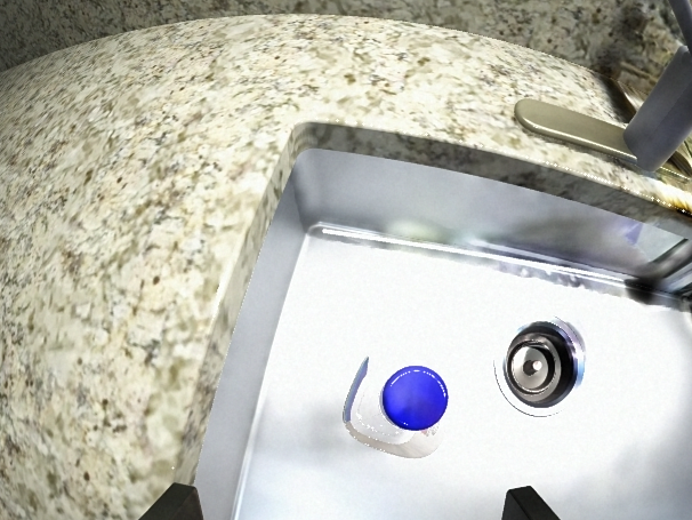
The spot at (327, 7): lateral and vertical shift needed to align the TCP?
[A] right by 3.4 cm, up by 36.2 cm
[B] left by 3.4 cm, up by 36.2 cm
[C] right by 3.4 cm, down by 36.2 cm
[D] left by 3.4 cm, down by 36.2 cm

B

After going 29 cm forward, am I still short of the spot at (506, 86)?
[A] Yes
[B] No

B

How far apart sideways are the gripper tips and the spot at (506, 86), and in what direction?
[A] left by 12.8 cm
[B] right by 12.8 cm

B

With 40 cm more along my pointing direction, would I still be short of the spot at (327, 7)?
[A] No
[B] Yes

A

